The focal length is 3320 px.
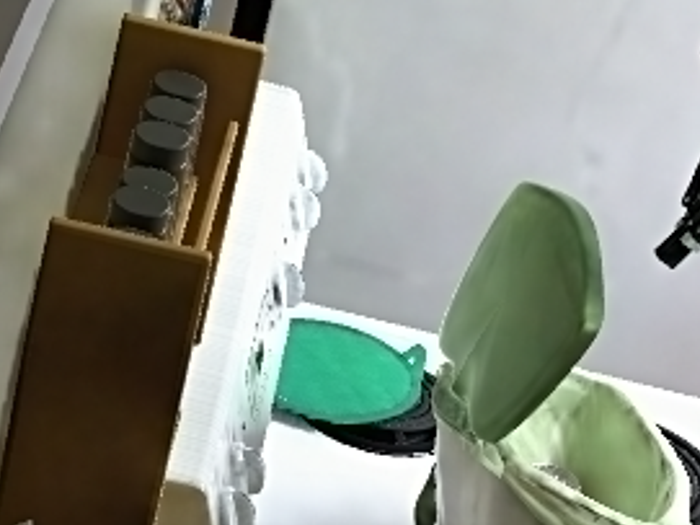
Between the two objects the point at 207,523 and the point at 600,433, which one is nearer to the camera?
the point at 207,523

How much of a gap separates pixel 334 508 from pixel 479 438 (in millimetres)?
354

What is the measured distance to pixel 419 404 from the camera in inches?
135.80

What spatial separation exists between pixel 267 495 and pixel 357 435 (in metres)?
0.205

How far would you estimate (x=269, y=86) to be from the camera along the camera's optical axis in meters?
3.419

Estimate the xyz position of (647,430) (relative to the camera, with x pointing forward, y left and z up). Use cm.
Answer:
(308.4, -27.6, -15.6)

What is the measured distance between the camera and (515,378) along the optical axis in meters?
2.874

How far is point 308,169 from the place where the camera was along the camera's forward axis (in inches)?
133.58

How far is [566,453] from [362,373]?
1.058 feet

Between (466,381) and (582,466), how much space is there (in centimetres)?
24.8

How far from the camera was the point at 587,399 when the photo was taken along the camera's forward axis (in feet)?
10.347

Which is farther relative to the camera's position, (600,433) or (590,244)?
(600,433)

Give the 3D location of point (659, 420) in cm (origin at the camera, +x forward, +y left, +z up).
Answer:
(351.0, -32.8, -16.7)

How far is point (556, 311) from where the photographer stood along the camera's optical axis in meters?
2.856

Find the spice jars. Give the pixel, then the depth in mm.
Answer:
(140, 200), 2185 mm

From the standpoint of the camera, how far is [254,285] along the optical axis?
3.077 m

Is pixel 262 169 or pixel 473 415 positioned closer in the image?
pixel 473 415

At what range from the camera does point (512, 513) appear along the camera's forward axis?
9.662 feet
